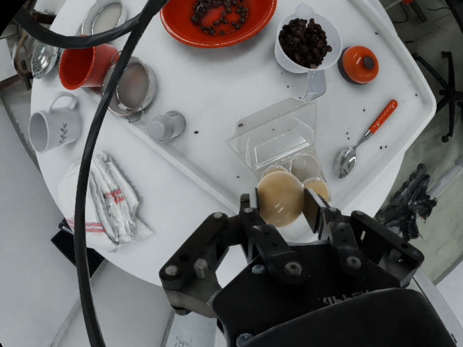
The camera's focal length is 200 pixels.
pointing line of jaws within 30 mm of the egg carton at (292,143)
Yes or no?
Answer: no
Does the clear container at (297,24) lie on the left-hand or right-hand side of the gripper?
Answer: right
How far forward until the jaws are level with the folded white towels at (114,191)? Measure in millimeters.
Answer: 140 mm
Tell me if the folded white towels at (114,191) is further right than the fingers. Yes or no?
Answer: no
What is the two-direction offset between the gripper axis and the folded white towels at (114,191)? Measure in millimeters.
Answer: 268 mm to the left, 53 mm down
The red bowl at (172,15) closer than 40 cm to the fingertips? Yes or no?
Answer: yes
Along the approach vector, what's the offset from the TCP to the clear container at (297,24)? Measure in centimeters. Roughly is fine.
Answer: 10 cm
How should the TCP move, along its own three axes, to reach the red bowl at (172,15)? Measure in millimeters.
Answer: 134 mm to the left, 229 mm up, 137 mm forward
